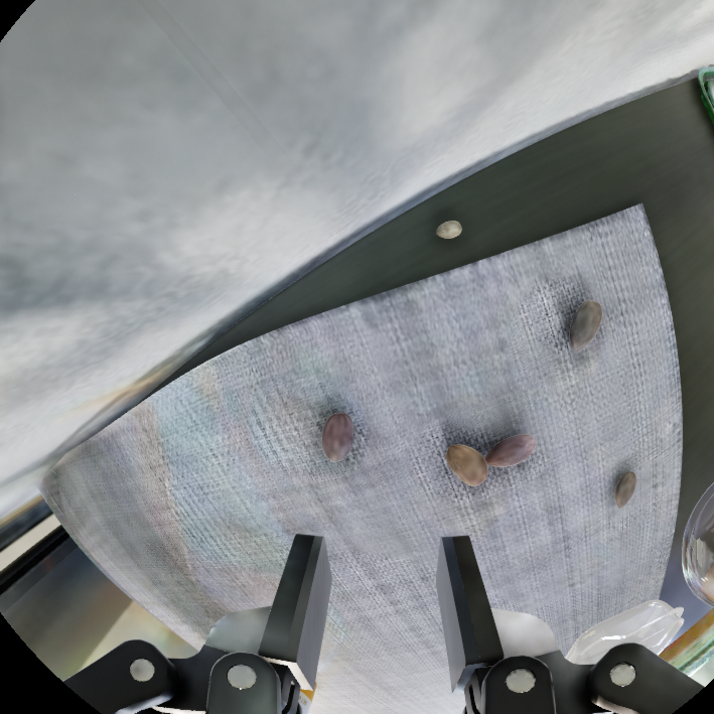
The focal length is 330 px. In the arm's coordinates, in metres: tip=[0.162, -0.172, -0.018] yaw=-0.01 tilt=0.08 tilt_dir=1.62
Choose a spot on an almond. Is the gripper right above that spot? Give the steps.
Almond: pixel (586, 331)
Spot straight below the gripper: (384, 488)
Gap right in the picture ≈ 0.067 m
Gap up in the picture ≈ 0.059 m
Picture right, in the arm's axes = (cos(yaw), sin(yaw)) = (cos(-0.01), sin(-0.01)) = (1.000, -0.010)
Picture up, in the arm's axes = (-sin(yaw), cos(yaw)) = (0.010, 1.000)
Move = gap right × picture right + gap up × picture up = 0.067 × (1.000, -0.010) + 0.059 × (0.010, 1.000) = (0.068, 0.058) m
New position = tip + move = (0.162, -0.172) + (0.068, 0.058) = (0.230, -0.114) m
Length of the move = √(0.068² + 0.058²) = 0.089 m
Lined up (within 0.02 m)? 0.089 ≥ 0.02, so no
